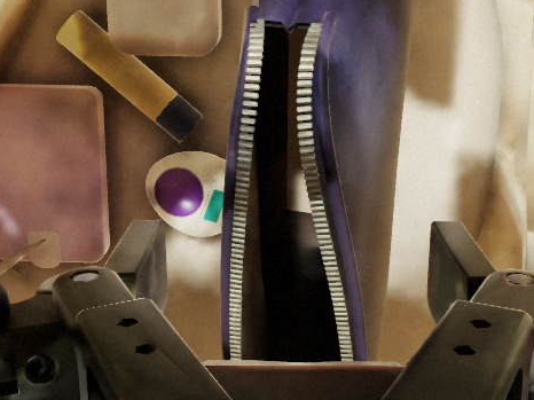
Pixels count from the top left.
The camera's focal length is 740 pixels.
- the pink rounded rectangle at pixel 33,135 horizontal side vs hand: left
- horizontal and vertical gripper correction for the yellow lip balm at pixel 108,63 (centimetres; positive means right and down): (-7.7, -3.2)
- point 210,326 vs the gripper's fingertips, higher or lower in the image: lower
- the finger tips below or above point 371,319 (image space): above
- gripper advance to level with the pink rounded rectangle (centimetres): 13.4
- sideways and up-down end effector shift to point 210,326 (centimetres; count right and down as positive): (-4.0, 9.5)
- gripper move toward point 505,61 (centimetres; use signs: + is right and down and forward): (9.2, -3.1, 15.4)
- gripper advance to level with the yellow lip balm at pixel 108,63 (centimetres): 13.7
